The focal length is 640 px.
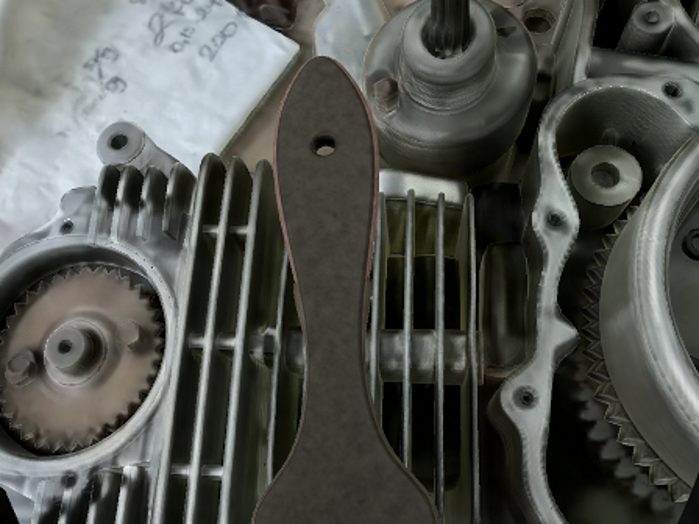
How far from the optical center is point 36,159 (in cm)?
50.4

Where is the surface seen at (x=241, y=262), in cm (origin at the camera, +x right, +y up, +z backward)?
(-3.9, 0.0, -23.0)

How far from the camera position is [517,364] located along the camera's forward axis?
0.199 m

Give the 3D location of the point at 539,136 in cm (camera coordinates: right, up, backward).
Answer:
(6.1, 4.0, -20.8)

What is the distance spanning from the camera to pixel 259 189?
213 millimetres

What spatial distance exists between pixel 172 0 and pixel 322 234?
1.485 feet

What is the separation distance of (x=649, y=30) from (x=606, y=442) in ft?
0.446

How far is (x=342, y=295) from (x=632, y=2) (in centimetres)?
16.6

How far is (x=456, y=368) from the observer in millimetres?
199

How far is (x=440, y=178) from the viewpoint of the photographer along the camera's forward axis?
0.240 meters

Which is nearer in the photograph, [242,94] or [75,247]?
[75,247]

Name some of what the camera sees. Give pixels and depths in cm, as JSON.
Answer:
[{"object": "flat paintbrush", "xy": [365, 495], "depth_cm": 15.1}]

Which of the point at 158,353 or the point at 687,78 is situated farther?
the point at 158,353

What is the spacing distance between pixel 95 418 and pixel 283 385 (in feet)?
0.269

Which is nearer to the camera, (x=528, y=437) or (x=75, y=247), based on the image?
(x=528, y=437)

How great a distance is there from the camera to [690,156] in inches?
6.02

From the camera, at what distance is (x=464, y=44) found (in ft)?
0.684

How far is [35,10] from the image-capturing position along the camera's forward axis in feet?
1.703
